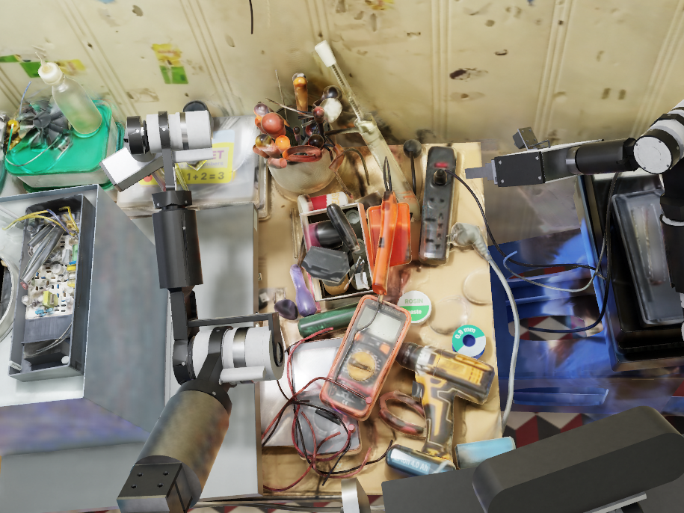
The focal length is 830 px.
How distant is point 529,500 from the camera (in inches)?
23.64

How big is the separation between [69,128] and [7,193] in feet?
0.55

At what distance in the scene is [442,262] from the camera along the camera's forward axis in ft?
4.82

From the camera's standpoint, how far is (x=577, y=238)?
1.76 metres

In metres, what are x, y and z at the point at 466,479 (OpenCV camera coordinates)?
(0.118, 0.212, 0.781)

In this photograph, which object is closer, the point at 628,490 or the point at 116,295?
the point at 628,490

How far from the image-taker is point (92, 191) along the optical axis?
1229 mm

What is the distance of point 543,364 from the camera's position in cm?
167.7

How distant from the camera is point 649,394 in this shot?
5.727 ft

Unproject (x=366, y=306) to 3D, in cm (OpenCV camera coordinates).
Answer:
(4.0, 8.1, 134.5)

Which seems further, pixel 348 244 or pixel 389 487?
pixel 348 244

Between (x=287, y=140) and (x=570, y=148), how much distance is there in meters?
0.47

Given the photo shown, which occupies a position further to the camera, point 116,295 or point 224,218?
point 224,218

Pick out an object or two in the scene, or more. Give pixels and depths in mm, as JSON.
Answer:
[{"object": "orange digital multimeter", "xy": [364, 363], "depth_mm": 1312}, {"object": "cordless drill", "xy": [433, 368], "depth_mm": 1344}, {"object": "black cooker", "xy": [661, 356], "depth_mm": 1488}]

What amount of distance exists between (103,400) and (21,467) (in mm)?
333

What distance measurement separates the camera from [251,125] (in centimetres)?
156.0

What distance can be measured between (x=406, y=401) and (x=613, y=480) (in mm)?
778

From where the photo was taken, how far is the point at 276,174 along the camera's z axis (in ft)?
4.97
